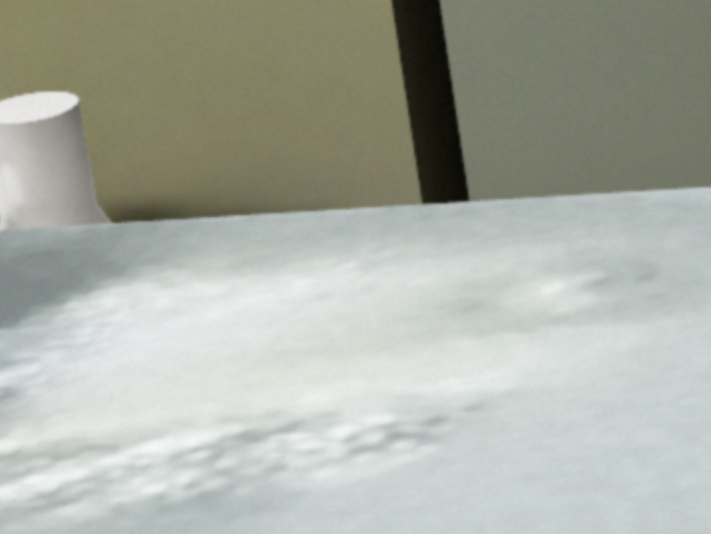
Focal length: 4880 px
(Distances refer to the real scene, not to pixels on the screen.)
Prompt: The point at (x=608, y=507) is how far from the point at (x=54, y=331)?
Response: 17.0 cm.

Prompt: I'd like the distance from the camera to the point at (x=132, y=200).
Response: 121.2 cm.

Prompt: Estimate the true distance between the point at (x=441, y=393) and the point at (x=0, y=194).
Response: 21.0 cm.

Prompt: The point at (x=608, y=507): more than 160 cm from the lens or not? Answer yes or no.
Response: No.

Prompt: Checking: how far is the point at (x=0, y=194) from my camera right now?
Response: 109.4 cm.

Prompt: Are the camera and the point at (x=343, y=435) less than 40 cm apart? Answer yes or no.
Response: No.

